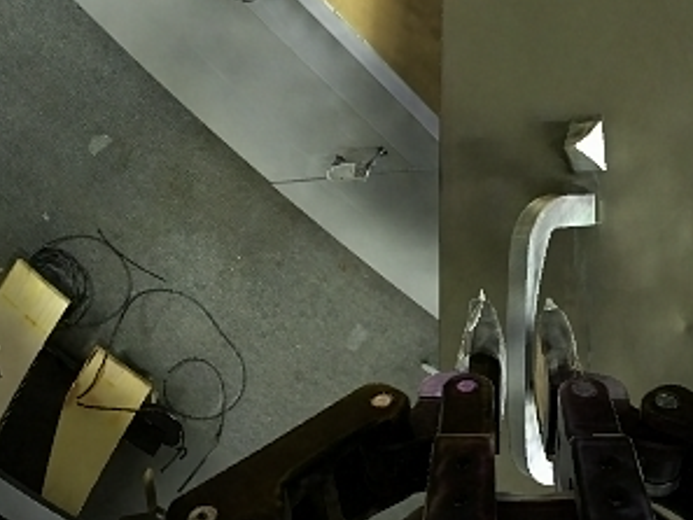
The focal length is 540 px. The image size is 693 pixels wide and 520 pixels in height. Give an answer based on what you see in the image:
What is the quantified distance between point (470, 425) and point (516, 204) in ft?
0.363

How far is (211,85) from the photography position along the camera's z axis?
790 millimetres

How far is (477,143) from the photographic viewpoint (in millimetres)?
212

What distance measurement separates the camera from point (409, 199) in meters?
0.660

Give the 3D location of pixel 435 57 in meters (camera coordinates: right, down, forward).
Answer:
(0.061, -0.150, 0.375)

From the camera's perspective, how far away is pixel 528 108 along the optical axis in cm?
18.1

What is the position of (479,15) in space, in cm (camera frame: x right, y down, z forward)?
(5.2, -10.3, 20.5)

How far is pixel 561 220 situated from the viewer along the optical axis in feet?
0.479

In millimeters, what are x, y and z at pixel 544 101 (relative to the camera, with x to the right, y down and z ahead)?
(68, -56, 172)

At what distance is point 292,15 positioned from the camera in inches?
16.91

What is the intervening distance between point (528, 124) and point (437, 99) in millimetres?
210

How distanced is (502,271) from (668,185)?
8.3 cm

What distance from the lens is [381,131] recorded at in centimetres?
52.8

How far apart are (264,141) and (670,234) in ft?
2.613

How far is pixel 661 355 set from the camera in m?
0.133

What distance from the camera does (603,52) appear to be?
0.476ft
